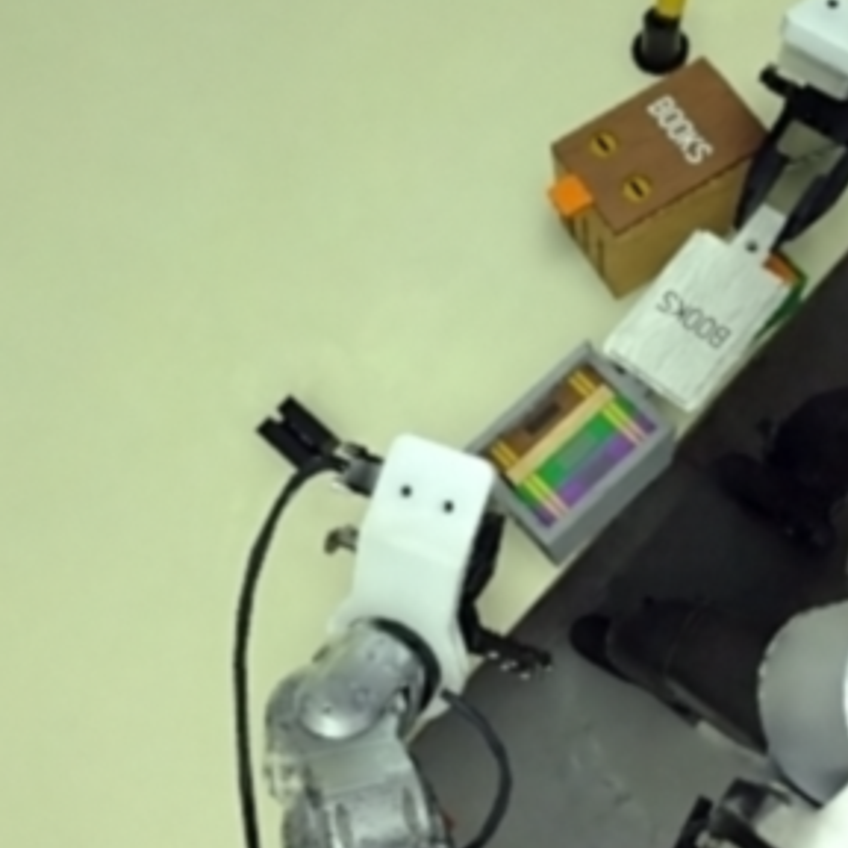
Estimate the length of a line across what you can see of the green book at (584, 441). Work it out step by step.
True span ~ 8.5 cm
Opposite edges: (524, 502), (626, 400)
Span in the image = sqrt((626 - 524)**2 + (502 - 400)**2) = 144 px
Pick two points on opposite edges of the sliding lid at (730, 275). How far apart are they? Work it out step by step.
True span ~ 13.3 cm
Opposite edges: (645, 383), (779, 214)
Span in the image = sqrt((779 - 645)**2 + (383 - 214)**2) = 216 px
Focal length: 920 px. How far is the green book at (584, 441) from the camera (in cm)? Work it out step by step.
Distance from the camera = focal length * true span / span in the image = 920 * 8.5 / 144 = 54.3 cm
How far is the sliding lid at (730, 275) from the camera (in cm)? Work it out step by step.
Distance from the camera = focal length * true span / span in the image = 920 * 13.3 / 216 = 56.6 cm
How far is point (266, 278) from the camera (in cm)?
67.5
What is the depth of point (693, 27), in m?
0.705
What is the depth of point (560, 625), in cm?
133.7
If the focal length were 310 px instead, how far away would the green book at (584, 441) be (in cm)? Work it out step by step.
Distance from the camera = focal length * true span / span in the image = 310 * 8.5 / 144 = 18.3 cm
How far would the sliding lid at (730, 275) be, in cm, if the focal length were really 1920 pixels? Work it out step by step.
Distance from the camera = focal length * true span / span in the image = 1920 * 13.3 / 216 = 118.2 cm
